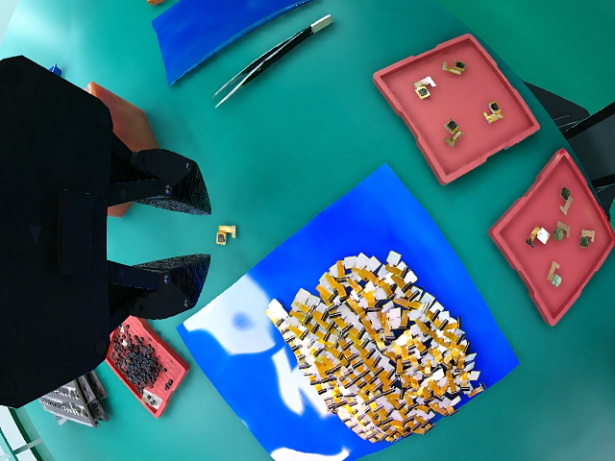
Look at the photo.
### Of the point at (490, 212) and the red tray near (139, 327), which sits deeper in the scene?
The red tray near (139, 327) sits farther back.

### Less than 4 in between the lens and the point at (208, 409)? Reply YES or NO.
NO

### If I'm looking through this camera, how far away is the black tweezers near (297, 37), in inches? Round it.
That's 8 in.

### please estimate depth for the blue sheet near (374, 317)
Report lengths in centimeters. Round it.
I'd say 19 cm.

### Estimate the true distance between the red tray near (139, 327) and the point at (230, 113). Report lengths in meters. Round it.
~0.23 m

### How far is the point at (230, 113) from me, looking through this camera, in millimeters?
Close to 221 mm.

